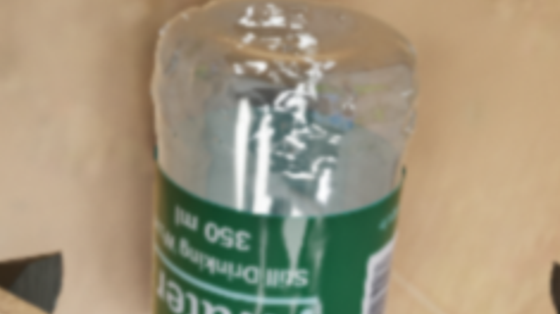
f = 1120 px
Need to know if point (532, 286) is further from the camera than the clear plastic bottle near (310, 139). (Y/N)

Y.

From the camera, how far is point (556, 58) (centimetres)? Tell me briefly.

From the lens, point (556, 58) is about 30.7 cm away.

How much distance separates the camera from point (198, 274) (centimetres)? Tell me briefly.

From where the picture was taken, point (198, 274) is about 23.5 cm away.

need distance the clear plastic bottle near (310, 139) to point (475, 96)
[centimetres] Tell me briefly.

Measured point to point, the clear plastic bottle near (310, 139) and point (475, 96) are 9.8 cm apart.

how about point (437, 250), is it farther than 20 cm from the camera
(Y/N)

Y.

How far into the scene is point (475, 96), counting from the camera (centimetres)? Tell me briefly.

The distance between the lens and point (475, 96) is 30.1 cm.

